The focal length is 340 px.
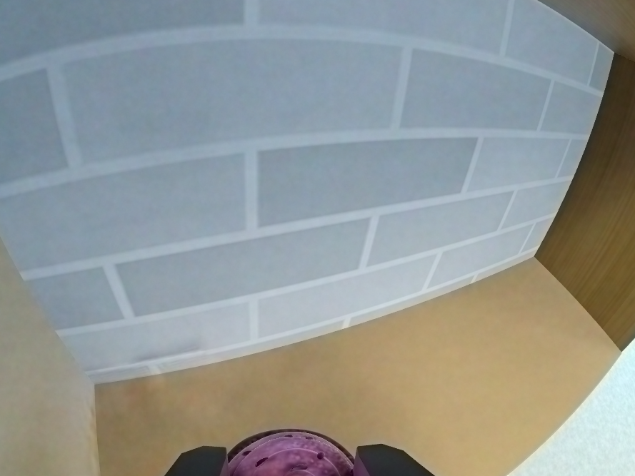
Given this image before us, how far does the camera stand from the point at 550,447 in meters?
0.87

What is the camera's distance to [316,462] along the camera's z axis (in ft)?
0.26

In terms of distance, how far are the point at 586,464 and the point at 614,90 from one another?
136.4 centimetres

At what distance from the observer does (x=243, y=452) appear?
0.09m

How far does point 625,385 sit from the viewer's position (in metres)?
1.05

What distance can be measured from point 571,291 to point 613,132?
139 millimetres

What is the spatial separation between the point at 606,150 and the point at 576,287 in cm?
11.8

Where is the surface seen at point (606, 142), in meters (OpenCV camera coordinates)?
(0.228, -0.072, 0.195)

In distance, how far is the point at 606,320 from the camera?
0.21 meters

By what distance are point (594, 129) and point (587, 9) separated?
159 mm

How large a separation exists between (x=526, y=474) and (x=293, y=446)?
123.7 cm

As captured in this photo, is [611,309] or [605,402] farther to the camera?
[605,402]

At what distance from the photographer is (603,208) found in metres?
0.21

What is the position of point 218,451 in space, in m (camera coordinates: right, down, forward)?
(-0.025, 0.059, 0.078)

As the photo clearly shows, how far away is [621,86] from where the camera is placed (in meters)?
0.17

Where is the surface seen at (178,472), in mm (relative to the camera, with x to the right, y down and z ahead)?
(-32, 58, 65)

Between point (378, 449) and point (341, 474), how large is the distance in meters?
0.01

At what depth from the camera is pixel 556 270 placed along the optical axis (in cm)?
26.1

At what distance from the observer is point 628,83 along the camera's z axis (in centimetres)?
16.2
